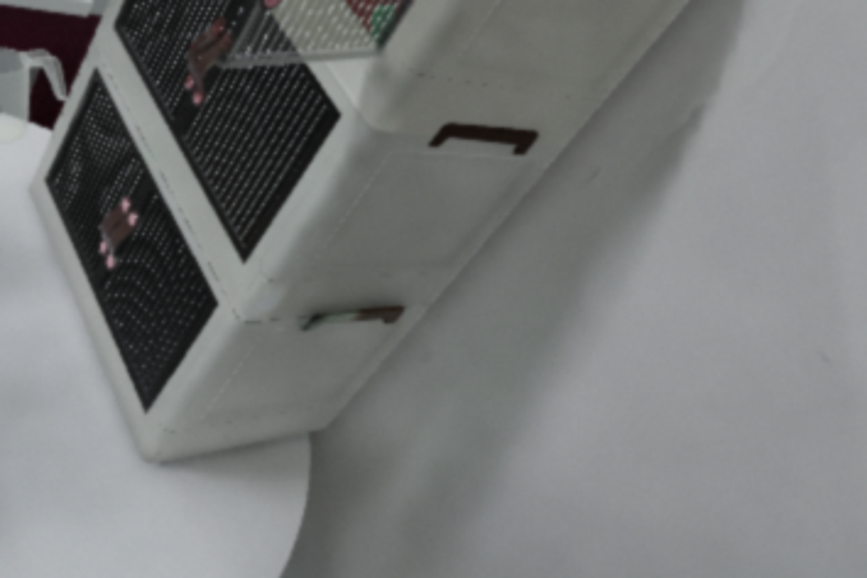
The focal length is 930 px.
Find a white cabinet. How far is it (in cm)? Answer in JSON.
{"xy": [202, 258], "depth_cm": 99.9}
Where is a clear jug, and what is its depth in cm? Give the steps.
Location: (1, 91)
Edges: (12, 48), (12, 141)
Size in the image = 141 - 48 = 93 px
True size ≈ 10.6 cm
Depth = focal length · true size / size in the image = 930 · 10.6 / 93 = 106.0 cm
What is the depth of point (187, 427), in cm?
107.7
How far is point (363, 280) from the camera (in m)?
1.006
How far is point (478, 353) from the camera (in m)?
1.122
